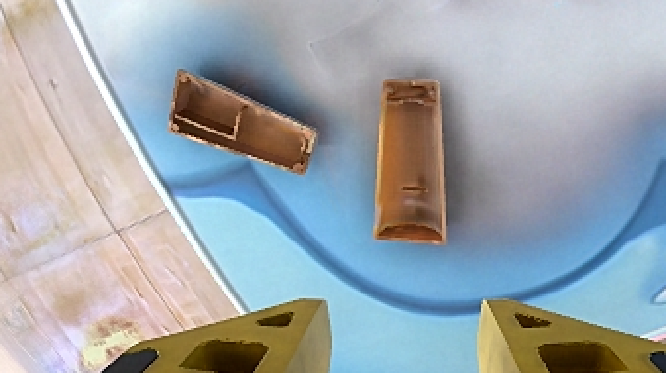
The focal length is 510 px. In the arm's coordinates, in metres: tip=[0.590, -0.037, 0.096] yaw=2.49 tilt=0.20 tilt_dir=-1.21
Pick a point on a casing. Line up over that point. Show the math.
Casing: at (191, 116)
Going straight down, the gripper lands at: (439, 195)
Error right in the picture ≈ -0.079 m
Error up in the picture ≈ 0.021 m
Picture right, in the arm's axes = (cos(yaw), sin(yaw)) = (cos(2.49), sin(2.49)) = (-0.795, 0.606)
Picture up, in the arm's axes = (-sin(yaw), cos(yaw)) = (-0.606, -0.795)
Move = error right × picture right + error up × picture up = -0.079 × (-0.795, 0.606) + 0.021 × (-0.606, -0.795) = (0.050, -0.065) m
Target = tip + move = (0.590, -0.037) + (0.050, -0.065) = (0.640, -0.102) m
Distance to move = √(0.050² + (-0.065)²) = 0.082 m
Already lined up (within 0.02 m)? 0.082 ≥ 0.02, so no
